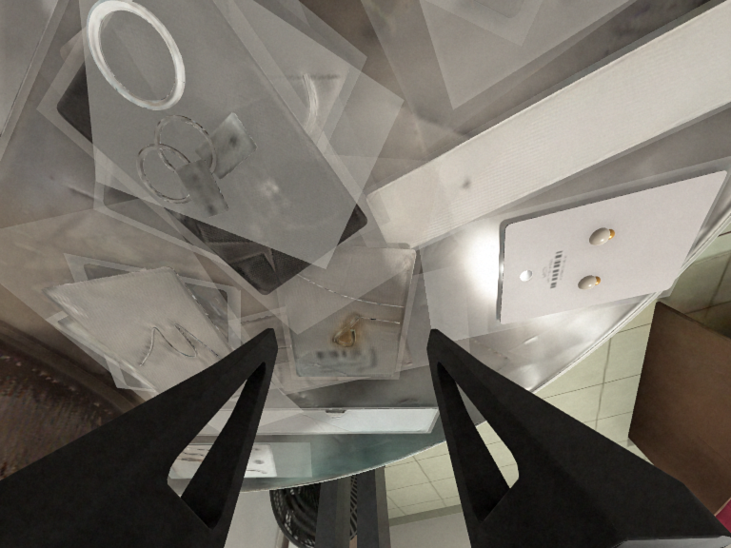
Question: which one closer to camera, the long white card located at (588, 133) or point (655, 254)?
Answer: the long white card located at (588, 133)

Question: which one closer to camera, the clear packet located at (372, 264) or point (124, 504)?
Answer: point (124, 504)

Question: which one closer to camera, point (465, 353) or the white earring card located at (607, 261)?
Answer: point (465, 353)

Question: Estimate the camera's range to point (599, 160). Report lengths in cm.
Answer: 8.4 centimeters

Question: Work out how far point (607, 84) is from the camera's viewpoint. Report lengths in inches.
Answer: 2.9 inches

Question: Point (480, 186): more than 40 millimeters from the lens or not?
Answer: yes

